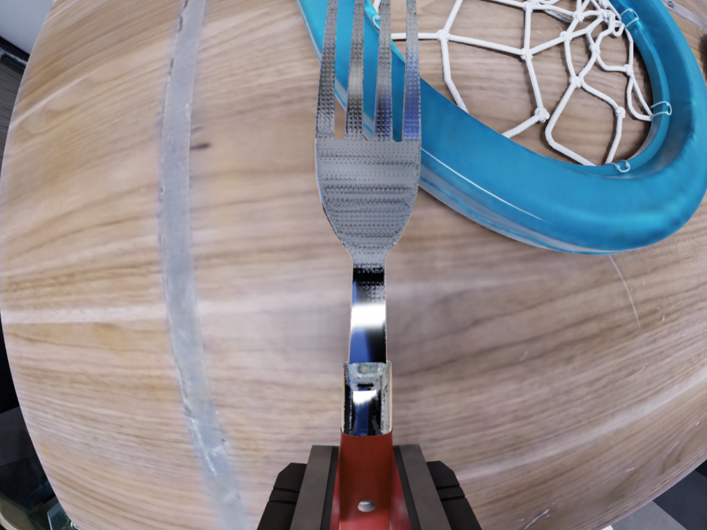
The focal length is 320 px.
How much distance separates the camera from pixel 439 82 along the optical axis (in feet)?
0.464

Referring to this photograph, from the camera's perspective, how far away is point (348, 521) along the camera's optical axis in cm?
6.3

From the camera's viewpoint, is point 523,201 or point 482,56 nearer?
point 523,201

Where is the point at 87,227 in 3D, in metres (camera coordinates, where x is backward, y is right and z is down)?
(-0.148, -0.162, -0.023)

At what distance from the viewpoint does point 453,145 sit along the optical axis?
0.104 metres

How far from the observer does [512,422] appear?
5.51 inches

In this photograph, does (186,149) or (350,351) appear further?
(186,149)

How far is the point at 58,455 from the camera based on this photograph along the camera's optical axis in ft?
0.495

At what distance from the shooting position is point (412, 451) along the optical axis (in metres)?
0.066

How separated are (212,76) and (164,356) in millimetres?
155

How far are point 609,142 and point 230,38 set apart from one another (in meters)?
0.231

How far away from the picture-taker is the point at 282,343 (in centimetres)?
14.4

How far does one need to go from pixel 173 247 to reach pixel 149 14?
18.1 centimetres

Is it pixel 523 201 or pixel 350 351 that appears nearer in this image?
pixel 350 351

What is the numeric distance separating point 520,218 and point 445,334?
6.4 centimetres

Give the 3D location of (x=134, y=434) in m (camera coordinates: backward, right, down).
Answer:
(-0.147, -0.136, 0.105)

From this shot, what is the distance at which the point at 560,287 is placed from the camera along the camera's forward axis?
0.139 metres
